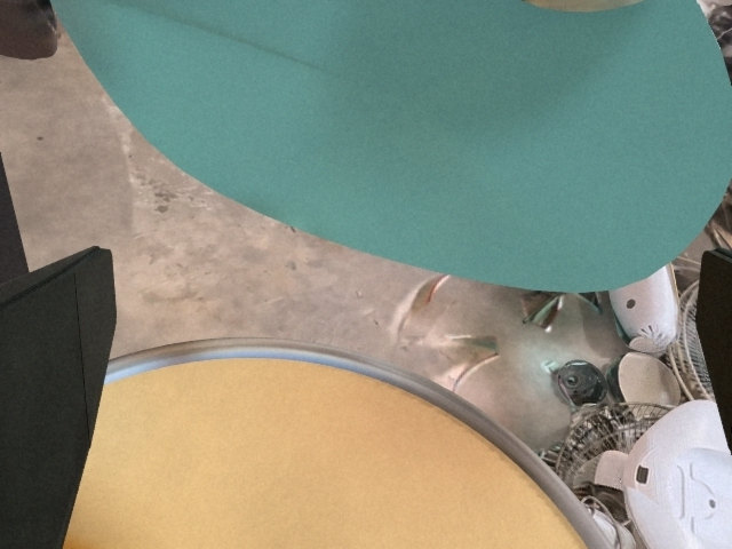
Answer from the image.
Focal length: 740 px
In camera coordinates, the black hub at column 590, row 388 has a depth of 111cm.
In the comparison between the point at column 636, row 359 and the point at column 470, row 118, the closer to the camera is the point at column 470, row 118.
From where the picture was taken, the point at column 420, row 209 is about 27cm away.
From the look of it, the point at column 73, row 424 is 10cm from the camera.
The point at column 495, row 124 is at a depth of 24cm.
Of the point at column 694, row 540 and the point at column 619, row 187, the one in front from the camera's view is the point at column 619, row 187.
